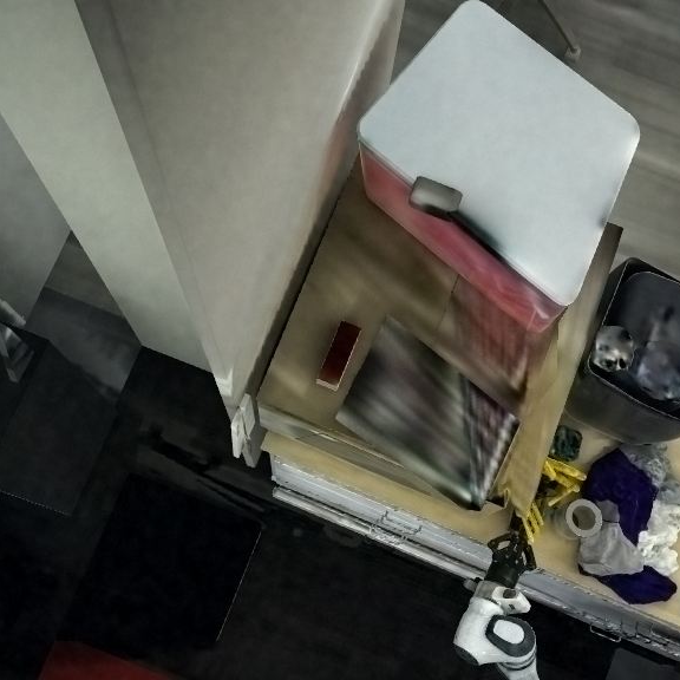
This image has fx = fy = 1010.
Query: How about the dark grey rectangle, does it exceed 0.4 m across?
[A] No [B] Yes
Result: A
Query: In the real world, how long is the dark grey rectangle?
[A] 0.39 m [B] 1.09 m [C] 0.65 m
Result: A
